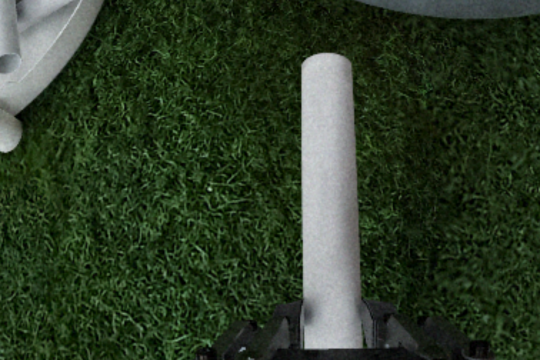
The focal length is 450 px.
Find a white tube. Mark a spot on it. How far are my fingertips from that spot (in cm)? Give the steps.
Where the fingertips would meet: pixel (331, 303), depth ≈ 23.5 cm
White tube: pixel (319, 93), depth ≈ 23.4 cm
Ahead = object depth − fingertip depth = 23.4 − 23.5 = -0.1 cm
Right of the fingertips ≈ -0.7 cm
Down from the fingertips ≈ -11.3 cm
Total distance = √(ahead² + right² + down²) = √((-0.1)² + (-0.7)² + (-11.3)²) = 11.3 cm
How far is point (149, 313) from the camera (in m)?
0.328
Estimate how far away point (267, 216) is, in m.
0.344
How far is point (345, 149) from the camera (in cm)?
23.0
